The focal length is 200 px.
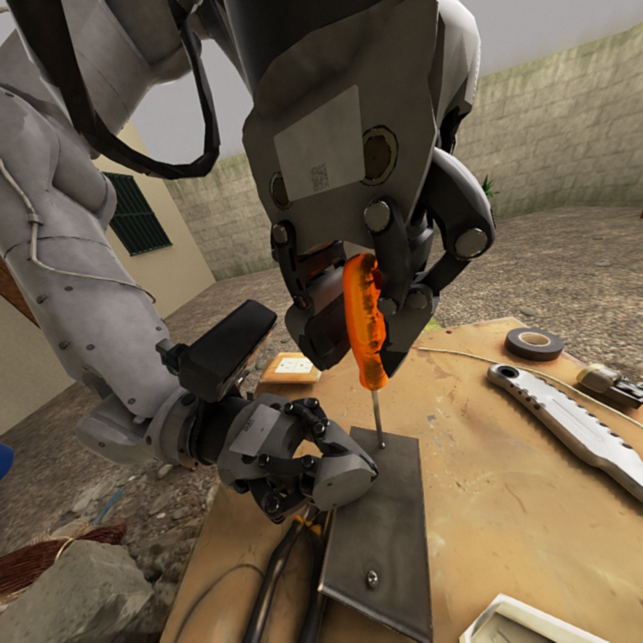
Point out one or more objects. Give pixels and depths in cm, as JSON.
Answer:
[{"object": "double outlet", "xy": [306, 370], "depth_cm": 32.5}, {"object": "silver utility knife", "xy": [628, 469], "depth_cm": 16.0}, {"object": "black handled pliers", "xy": [319, 523], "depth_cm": 18.0}, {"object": "black tape roll", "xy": [547, 347], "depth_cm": 27.0}]

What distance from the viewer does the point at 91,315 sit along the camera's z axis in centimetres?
18.6

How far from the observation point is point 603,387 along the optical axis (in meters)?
0.215

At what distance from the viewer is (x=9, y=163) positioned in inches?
7.35

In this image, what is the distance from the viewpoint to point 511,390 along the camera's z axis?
0.241 meters

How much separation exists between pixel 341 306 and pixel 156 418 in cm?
19.0

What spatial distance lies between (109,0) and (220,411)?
0.523 meters

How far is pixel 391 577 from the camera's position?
0.405 feet

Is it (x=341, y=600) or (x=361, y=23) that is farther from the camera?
(x=341, y=600)

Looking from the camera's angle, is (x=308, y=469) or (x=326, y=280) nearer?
(x=326, y=280)

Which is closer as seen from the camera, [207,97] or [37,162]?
[207,97]

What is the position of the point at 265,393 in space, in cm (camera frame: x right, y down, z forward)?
(-5.7, 7.4, 19.9)

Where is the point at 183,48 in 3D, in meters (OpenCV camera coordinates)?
(-0.208, -0.413, 0.296)

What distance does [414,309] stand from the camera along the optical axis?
0.256 ft

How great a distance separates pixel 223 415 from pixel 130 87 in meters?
0.449

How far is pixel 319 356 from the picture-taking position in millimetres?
106

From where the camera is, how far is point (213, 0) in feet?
0.766
